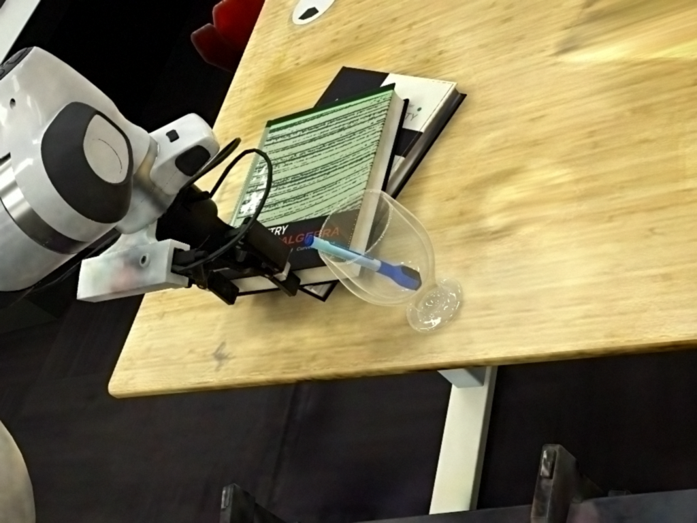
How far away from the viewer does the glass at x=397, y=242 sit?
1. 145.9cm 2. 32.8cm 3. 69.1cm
3
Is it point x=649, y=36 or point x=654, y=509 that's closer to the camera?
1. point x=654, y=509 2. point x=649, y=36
1
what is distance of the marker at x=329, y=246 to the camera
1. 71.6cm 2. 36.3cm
1
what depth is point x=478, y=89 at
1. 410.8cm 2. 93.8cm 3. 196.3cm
2
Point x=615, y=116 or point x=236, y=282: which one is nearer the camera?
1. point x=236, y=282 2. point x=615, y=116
2
